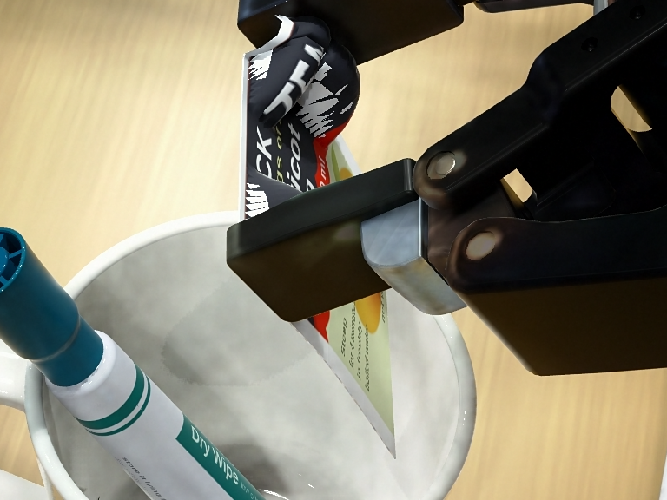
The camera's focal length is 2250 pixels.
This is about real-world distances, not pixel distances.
The distance from the point at <582, 425> to the point at <45, 220> is 15.5 centimetres.
The camera is separated from the marker at <115, 384> by 46.4 centimetres.
In camera coordinates, the point at <177, 210> has a depth of 61.6 centimetres.
The depth of the point at <81, 471> is 51.2 centimetres.
The marker at <115, 384> and the point at <457, 136> are 13.0 centimetres apart.
The estimated depth of the point at <582, 425> from the camera is 58.0 centimetres.
Judging by eye, the point at <310, 271> is 38.2 centimetres from the camera.
Judging by eye, the point at <457, 136> is 36.1 centimetres from the camera.
